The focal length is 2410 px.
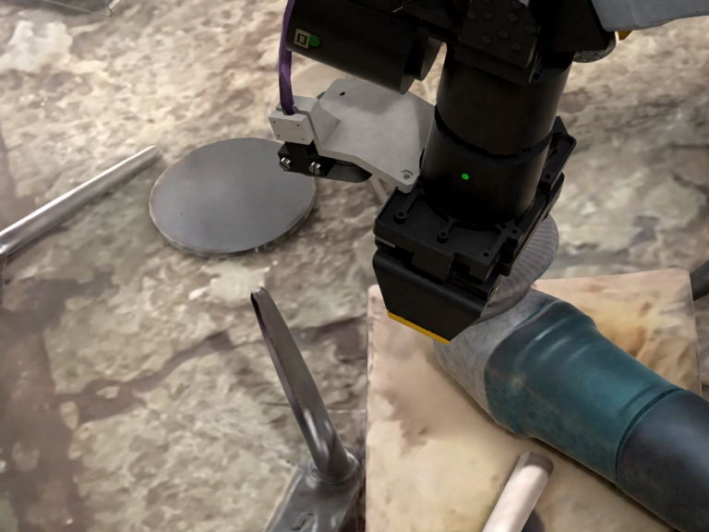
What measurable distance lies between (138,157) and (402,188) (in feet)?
1.936

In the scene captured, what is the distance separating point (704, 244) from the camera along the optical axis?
1.575m

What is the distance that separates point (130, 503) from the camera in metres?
1.501

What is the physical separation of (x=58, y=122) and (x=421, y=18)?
761 mm

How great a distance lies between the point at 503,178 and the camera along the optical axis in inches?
44.39

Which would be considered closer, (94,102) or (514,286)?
(514,286)

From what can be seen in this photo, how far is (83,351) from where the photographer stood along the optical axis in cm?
161.1

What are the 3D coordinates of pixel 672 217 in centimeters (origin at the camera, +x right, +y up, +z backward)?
(21.1, 3.2, -159.8)

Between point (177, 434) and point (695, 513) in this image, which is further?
point (177, 434)

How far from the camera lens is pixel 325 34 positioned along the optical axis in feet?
3.602

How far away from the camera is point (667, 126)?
5.454 feet

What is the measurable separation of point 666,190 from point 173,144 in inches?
14.43

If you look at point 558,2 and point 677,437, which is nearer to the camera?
point 558,2

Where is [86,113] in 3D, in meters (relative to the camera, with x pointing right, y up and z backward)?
(-0.199, 0.113, -1.791)

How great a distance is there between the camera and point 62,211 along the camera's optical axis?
1.684 meters

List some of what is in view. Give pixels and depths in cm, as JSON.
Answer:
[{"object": "metal bracket bar", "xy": [308, 491], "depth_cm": 147.5}, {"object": "grey round disc", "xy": [227, 218], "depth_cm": 166.7}]

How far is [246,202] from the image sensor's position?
1676 millimetres

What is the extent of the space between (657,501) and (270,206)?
1.781 ft
